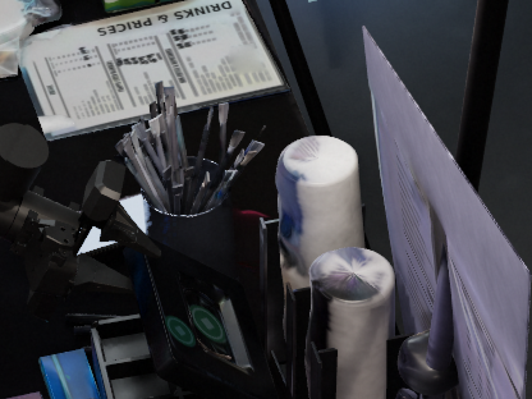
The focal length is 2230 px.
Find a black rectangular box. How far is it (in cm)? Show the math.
Pixel: (188, 317)
Edges: (96, 377), (256, 330)
Apparent size = sqrt((256 - 96)^2 + (377 - 330)^2) = 167 px
Physical size: about 18.3 cm
Distance = focal length * physical size / apparent size = 2230 * 18.3 / 167 = 244.4 cm
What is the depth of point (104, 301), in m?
2.572
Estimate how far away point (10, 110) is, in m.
2.808
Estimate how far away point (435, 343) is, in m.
1.989
